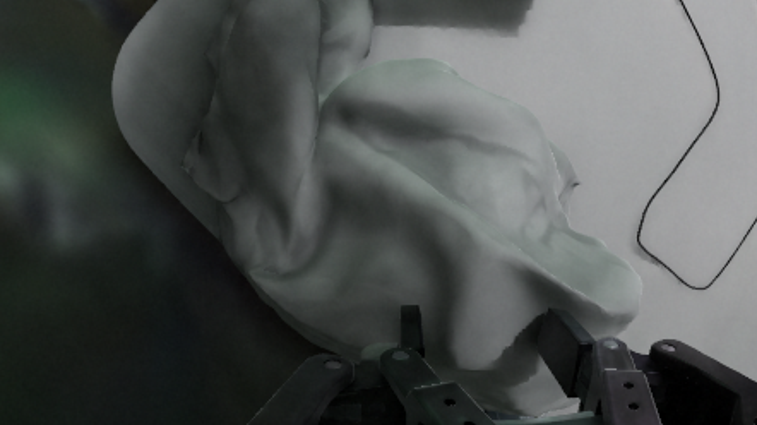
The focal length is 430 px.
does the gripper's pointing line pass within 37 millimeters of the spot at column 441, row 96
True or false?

false

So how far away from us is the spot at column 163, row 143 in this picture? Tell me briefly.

Depth: 333 millimeters.

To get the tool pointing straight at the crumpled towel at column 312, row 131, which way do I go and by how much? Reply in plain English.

79 millimeters left and 74 millimeters up in the end effector's frame.

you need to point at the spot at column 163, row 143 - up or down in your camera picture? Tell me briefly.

Needs to go up.

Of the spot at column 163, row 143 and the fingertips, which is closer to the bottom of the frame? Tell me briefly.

The fingertips are nearer the bottom of the frame than the spot at column 163, row 143.

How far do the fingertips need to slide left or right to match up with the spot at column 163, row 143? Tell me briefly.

About 228 millimeters left.

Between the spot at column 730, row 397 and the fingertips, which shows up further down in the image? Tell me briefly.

The spot at column 730, row 397 is further down in the image.

